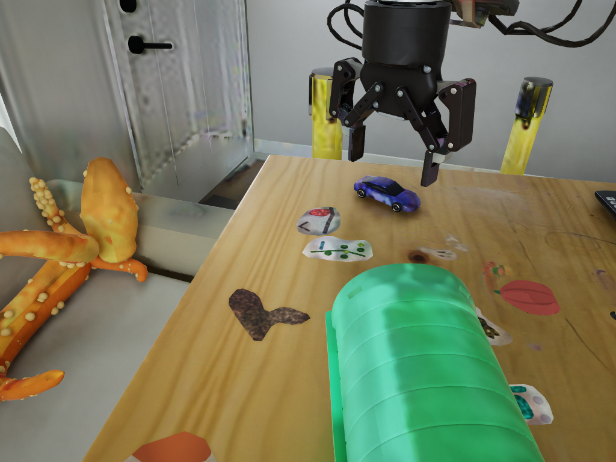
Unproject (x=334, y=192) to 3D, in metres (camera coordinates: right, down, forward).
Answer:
(0.030, -0.044, 0.512)

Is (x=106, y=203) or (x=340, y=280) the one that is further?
(x=106, y=203)

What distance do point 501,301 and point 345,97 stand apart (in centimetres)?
26.6

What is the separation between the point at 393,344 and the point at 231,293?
20.8cm

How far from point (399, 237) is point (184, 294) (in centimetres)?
20.7

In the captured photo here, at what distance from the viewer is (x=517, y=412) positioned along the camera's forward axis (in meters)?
0.162

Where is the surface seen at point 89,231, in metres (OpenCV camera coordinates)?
(-0.565, 0.001, 1.159)

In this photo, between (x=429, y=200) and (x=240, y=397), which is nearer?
(x=240, y=397)

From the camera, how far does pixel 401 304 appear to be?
19.7 cm

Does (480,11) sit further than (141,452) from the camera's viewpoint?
Yes

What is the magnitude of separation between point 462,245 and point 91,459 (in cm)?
33.9

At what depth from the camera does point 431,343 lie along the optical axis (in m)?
0.178

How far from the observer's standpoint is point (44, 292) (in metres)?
1.094

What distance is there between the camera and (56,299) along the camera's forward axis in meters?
1.106

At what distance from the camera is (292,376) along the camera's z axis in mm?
295

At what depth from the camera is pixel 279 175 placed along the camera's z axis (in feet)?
1.792

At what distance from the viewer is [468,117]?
0.395m
